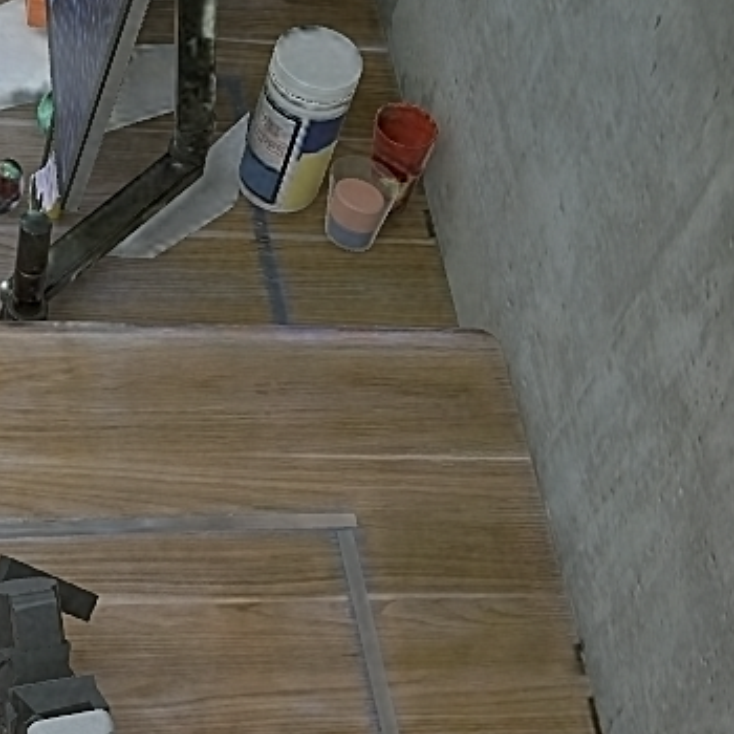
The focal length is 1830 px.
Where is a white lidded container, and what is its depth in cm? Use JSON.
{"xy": [309, 133], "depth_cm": 217.0}
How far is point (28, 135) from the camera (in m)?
2.27
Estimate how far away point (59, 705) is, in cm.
141.7
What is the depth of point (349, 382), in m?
2.00
